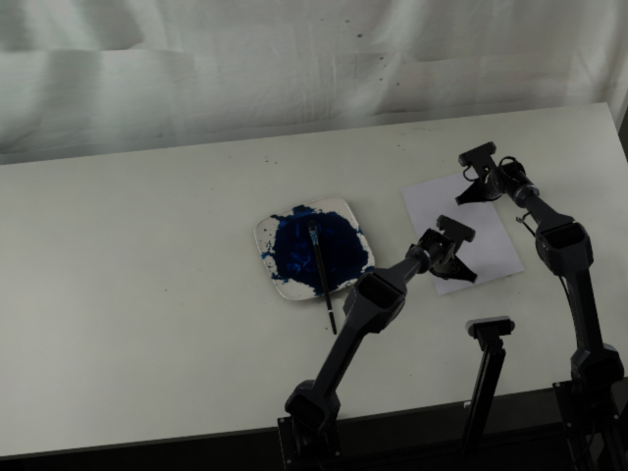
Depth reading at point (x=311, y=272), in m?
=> approx. 3.00 m
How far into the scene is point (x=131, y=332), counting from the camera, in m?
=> approx. 2.94 m
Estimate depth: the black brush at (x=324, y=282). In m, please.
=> approx. 2.96 m
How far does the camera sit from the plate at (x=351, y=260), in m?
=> approx. 3.01 m
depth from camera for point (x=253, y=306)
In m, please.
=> approx. 2.97 m
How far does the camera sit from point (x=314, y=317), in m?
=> approx. 2.96 m
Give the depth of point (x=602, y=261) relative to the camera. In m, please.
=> approx. 3.02 m
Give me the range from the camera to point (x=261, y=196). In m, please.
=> approx. 3.12 m
